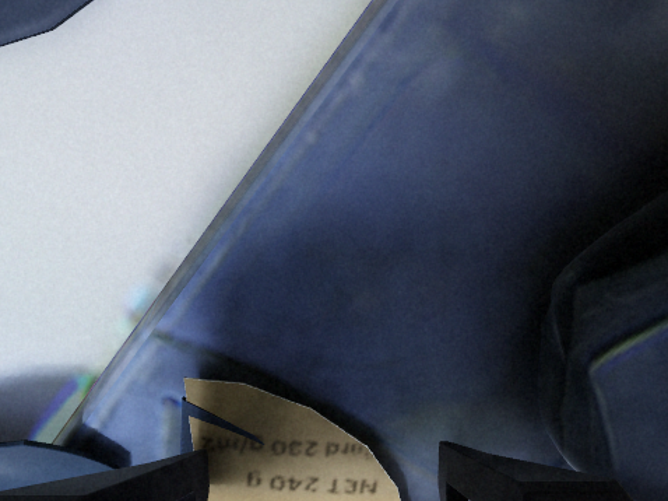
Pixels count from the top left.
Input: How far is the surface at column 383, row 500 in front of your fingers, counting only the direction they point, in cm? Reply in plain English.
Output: Around 0.7cm forward.
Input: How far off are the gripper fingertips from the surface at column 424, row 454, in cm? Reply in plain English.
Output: Something like 3.3cm.
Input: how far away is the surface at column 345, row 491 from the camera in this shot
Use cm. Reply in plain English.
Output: Close to 18.5cm.
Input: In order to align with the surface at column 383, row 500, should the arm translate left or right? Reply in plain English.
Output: Hmm, right.
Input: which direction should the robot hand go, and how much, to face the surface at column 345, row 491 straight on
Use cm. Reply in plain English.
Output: Go 0.7cm to the right and 1.2cm down.
